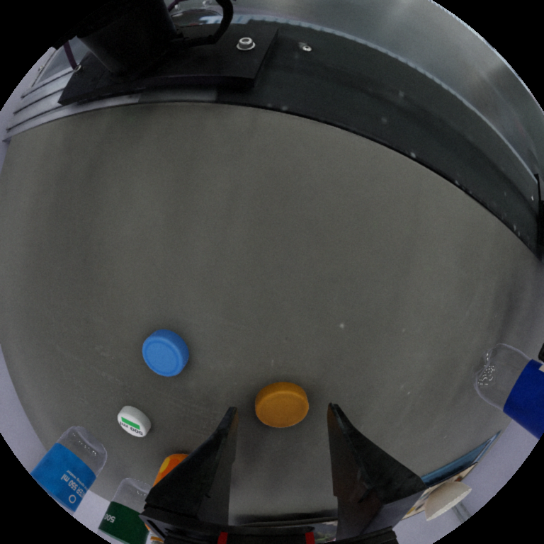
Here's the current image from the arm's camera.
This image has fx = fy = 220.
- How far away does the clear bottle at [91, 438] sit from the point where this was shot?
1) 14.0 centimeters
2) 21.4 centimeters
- 1
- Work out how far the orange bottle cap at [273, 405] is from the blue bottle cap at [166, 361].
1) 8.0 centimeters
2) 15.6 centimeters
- 1
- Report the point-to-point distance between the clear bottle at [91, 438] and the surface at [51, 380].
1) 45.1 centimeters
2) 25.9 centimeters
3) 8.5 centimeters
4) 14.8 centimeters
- 3
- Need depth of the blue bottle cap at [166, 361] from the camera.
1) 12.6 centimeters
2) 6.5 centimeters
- 1
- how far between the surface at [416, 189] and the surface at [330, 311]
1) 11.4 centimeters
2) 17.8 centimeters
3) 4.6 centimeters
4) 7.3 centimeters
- 1
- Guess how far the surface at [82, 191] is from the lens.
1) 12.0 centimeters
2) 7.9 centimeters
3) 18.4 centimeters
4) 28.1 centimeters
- 1
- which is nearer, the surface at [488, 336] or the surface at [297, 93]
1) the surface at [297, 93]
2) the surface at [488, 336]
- 1
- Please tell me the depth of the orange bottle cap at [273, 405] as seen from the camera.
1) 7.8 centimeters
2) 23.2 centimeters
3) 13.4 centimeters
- 3
